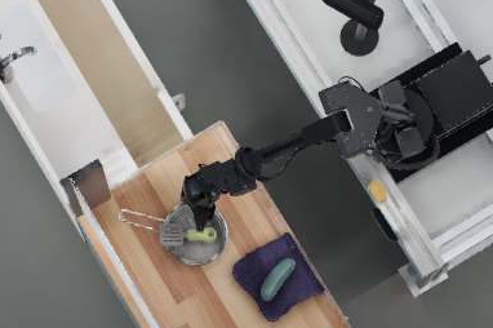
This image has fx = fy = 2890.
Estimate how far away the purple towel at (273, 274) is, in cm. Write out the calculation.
Actual size ~ 10.4 cm
Edge pixels: (257, 247), (293, 307)
Size in the image = sqrt((293 - 257)**2 + (307 - 247)**2) = 70 px
Depth = focal length * actual size / size in the image = 2890 * 10.4 / 70 = 429.4 cm
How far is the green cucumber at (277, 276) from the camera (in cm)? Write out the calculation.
Actual size ~ 7.2 cm
Edge pixels: (262, 298), (290, 259)
Size in the image = sqrt((290 - 262)**2 + (298 - 259)**2) = 48 px
Depth = focal length * actual size / size in the image = 2890 * 7.2 / 48 = 433.5 cm
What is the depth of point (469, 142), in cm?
439.8
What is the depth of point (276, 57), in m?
4.94
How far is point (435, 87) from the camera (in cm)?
432.3
